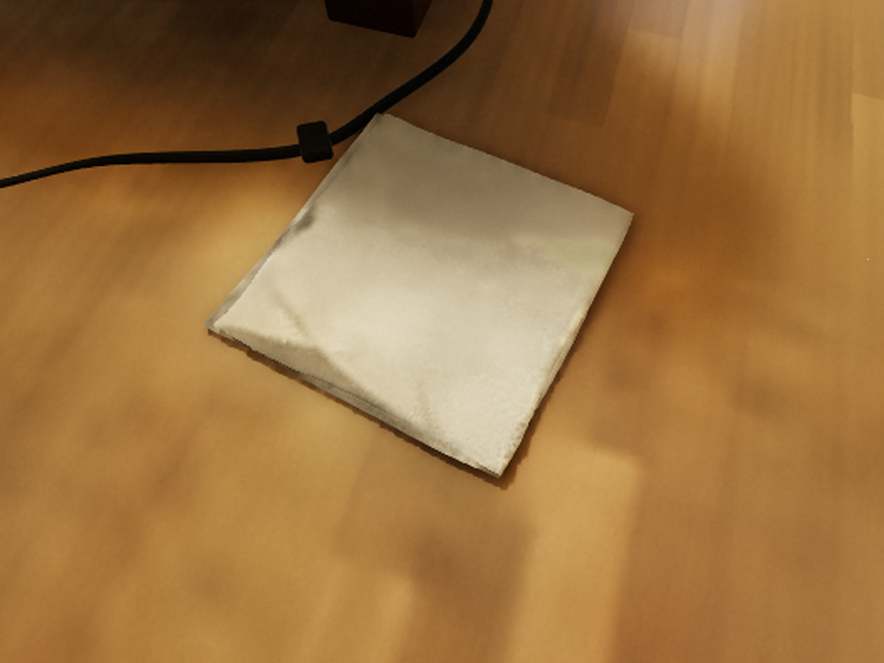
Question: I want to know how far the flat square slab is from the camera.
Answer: approx. 45.9 cm

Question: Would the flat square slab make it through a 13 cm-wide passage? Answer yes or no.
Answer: no

